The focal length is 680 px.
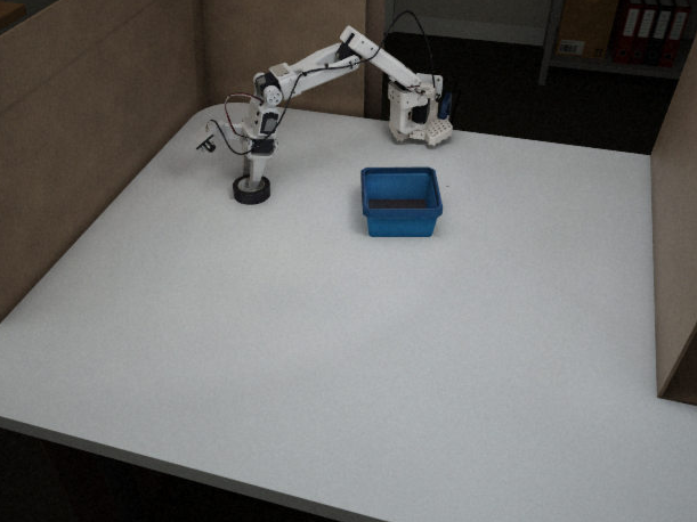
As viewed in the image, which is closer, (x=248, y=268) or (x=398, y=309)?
(x=398, y=309)

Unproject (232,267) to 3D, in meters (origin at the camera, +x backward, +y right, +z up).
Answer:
(-0.936, -0.162, -0.009)

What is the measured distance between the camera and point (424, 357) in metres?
0.816

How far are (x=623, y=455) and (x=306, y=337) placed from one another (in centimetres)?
37.2

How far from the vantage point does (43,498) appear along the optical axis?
1473 mm

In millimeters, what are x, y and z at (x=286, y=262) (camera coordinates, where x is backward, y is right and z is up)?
(-944, -86, -2)

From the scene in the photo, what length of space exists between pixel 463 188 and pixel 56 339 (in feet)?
2.090

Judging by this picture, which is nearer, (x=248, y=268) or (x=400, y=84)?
(x=248, y=268)

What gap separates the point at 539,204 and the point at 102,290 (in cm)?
65.3

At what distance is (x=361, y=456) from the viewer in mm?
712

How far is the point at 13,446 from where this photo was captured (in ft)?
5.156

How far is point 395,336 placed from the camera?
840 millimetres

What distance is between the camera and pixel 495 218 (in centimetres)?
102.4

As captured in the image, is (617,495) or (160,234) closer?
(617,495)

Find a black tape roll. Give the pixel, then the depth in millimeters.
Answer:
[242, 198], 1043 millimeters

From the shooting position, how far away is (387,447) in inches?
28.39

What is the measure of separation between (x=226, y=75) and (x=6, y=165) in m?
0.579

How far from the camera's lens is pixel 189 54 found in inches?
47.31

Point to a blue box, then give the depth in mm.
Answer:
(415, 210), 946 mm
